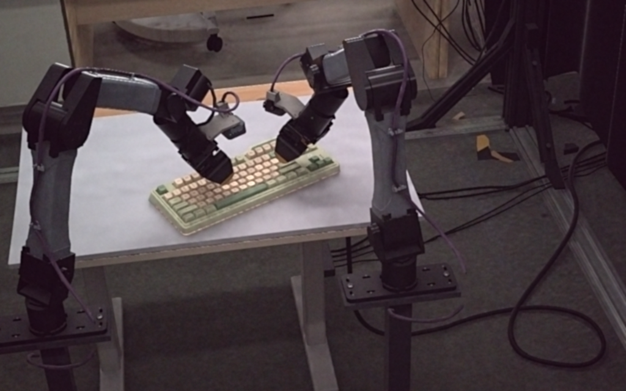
Which one is farther, camera-wise: the surface at column 428, row 332 or the surface at column 400, row 192?
the surface at column 428, row 332
Which one is farther, camera-wise: the surface at column 149, row 385 or the surface at column 13, row 243?
the surface at column 149, row 385
Which one is farther, camera-wise: the surface at column 357, row 197 or the surface at column 445, row 160?
the surface at column 445, row 160
